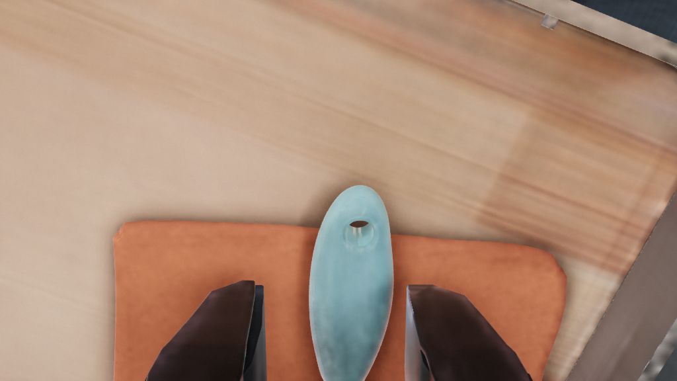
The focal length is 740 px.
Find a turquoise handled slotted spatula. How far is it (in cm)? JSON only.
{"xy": [345, 288], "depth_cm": 16.5}
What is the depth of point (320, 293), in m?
0.167
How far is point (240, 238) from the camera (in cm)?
17.4
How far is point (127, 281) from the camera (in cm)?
17.7
